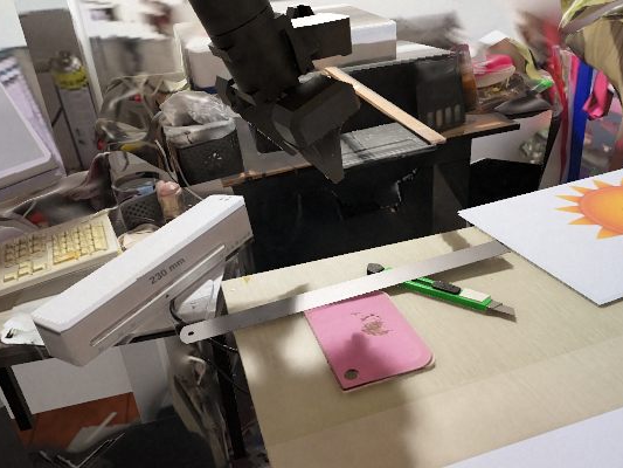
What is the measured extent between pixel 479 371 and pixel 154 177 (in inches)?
29.05

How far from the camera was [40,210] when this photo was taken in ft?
3.137

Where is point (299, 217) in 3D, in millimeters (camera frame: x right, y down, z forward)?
(-26, -38, 1188)

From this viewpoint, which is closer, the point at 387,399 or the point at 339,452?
the point at 339,452

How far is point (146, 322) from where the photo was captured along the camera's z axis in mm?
730

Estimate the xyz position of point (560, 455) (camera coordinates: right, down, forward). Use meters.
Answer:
(0.159, 0.142, 0.339)

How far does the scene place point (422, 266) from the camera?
54.0 cm

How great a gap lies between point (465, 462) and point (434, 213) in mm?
970

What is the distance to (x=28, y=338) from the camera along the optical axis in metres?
0.719

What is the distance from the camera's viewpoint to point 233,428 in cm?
130.5

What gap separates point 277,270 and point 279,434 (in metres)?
0.222

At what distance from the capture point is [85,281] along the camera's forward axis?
0.687m

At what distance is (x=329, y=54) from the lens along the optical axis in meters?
0.463

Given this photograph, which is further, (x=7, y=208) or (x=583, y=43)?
(x=7, y=208)

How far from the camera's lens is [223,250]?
809 millimetres

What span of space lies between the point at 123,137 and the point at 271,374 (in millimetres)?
793

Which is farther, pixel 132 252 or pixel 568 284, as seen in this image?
pixel 132 252
